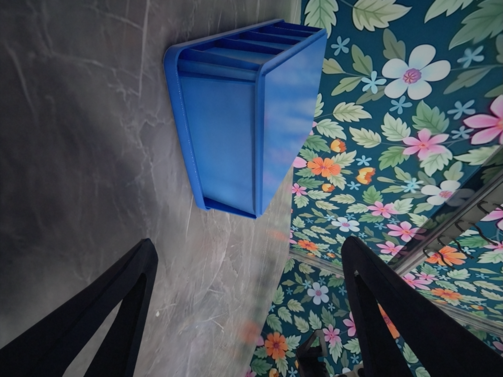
Distance from the claw tips to the blue bin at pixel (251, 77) is estimated at 91 mm.
To line the gripper up with the spot at pixel (448, 40), it needs to move 274 mm to the right.
Along the gripper's pointing direction, the spot at pixel (151, 134) lies ahead of the fingertips by 61 mm.
The spot at pixel (448, 40) appears at a camera distance of 321 mm.
Along the tool axis, the spot at pixel (70, 30) sits beyond the tool tip by 42 mm.
